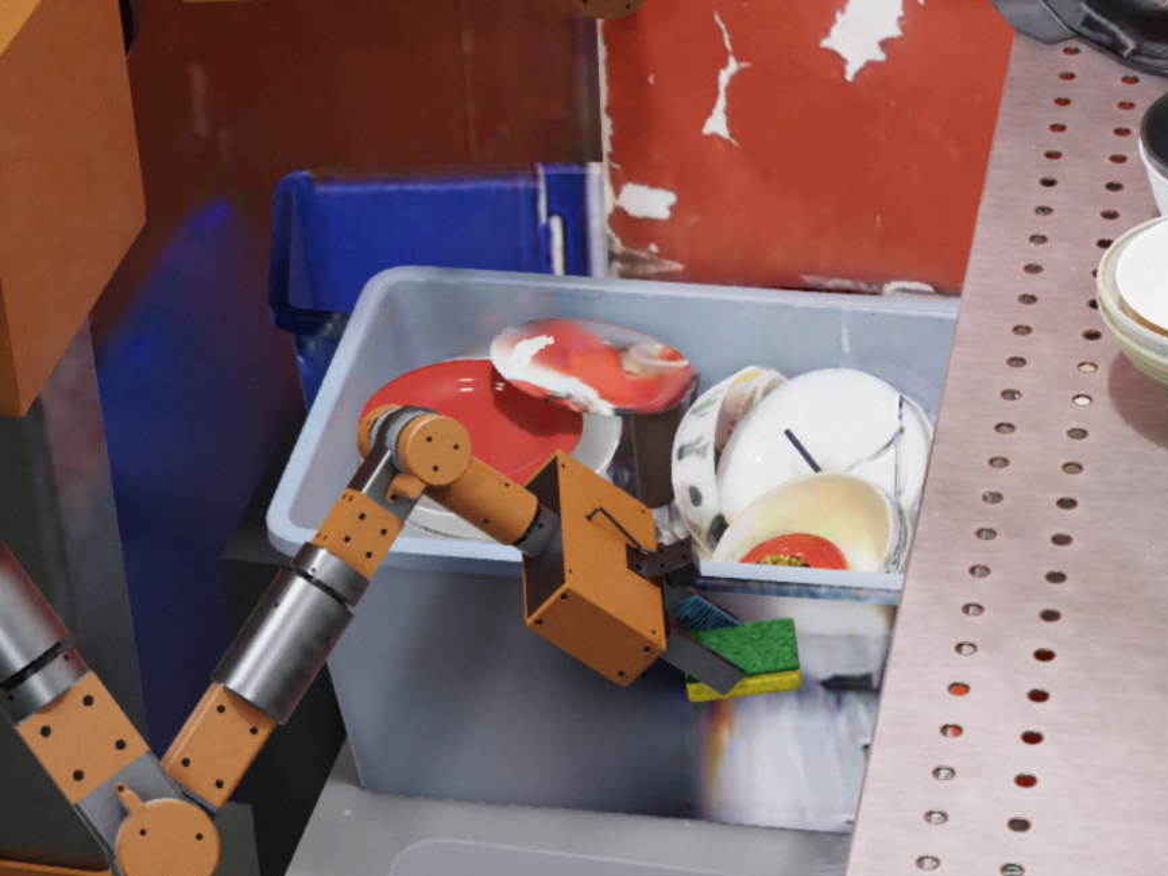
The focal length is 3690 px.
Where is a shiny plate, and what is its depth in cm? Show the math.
Location: (563, 354)
Endpoints: (491, 346), (694, 387)
Size in the image = sqrt((694 - 491)^2 + (387 - 346)^2) = 207 px
Physical size ≈ 17.7 cm
Depth = focal length * physical size / size in the image = 3690 * 17.7 / 207 = 315.5 cm
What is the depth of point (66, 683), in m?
2.297
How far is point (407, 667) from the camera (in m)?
3.028
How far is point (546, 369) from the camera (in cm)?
317.4
